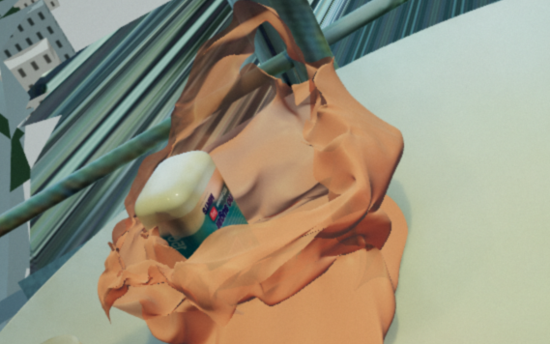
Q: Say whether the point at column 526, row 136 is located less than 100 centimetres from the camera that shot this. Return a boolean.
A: True
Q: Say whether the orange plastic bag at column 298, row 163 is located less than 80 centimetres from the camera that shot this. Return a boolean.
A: True
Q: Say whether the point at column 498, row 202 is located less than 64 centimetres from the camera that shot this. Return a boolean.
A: True
